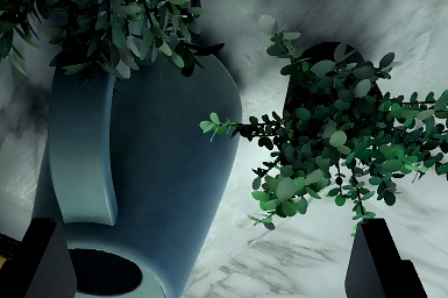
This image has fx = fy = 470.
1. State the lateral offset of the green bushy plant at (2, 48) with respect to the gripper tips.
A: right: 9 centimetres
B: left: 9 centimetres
B
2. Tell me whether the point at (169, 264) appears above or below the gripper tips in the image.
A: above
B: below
B
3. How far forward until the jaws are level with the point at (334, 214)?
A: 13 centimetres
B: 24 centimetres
B
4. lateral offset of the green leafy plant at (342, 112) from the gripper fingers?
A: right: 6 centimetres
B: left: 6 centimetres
A
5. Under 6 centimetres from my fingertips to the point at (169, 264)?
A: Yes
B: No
B
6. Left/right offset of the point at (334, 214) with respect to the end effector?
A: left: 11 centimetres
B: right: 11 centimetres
B
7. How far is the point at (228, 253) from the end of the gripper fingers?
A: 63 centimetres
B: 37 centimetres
B
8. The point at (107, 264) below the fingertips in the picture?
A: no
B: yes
B
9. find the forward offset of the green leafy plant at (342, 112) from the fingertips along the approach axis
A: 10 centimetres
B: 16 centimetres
A
